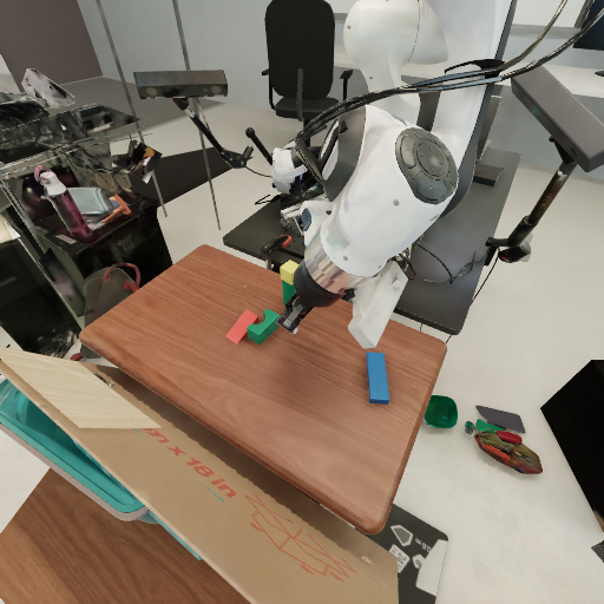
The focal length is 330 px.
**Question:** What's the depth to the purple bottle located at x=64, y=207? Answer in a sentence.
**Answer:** The depth of the purple bottle located at x=64, y=207 is 49.6 inches.

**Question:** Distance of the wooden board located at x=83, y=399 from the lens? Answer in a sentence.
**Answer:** From where the picture was taken, the wooden board located at x=83, y=399 is about 17.8 inches away.

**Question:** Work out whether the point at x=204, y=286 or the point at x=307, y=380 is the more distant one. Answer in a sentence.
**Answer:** Of the point at x=204, y=286 and the point at x=307, y=380, the one sitting further away is the point at x=204, y=286.

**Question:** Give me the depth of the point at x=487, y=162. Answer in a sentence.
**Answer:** The distance between the lens and the point at x=487, y=162 is 46.4 inches.

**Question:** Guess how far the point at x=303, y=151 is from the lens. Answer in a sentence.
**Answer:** The image puts the point at x=303, y=151 at a depth of 14.1 inches.

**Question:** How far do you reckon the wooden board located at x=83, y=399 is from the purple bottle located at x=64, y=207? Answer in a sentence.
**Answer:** The straight-line distance between the wooden board located at x=83, y=399 and the purple bottle located at x=64, y=207 is 44.2 inches.

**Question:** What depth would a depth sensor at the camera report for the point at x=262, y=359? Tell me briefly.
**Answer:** The depth at the point at x=262, y=359 is 22.7 inches.

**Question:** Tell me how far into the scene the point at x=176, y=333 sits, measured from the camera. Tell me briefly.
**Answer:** The depth of the point at x=176, y=333 is 24.3 inches.

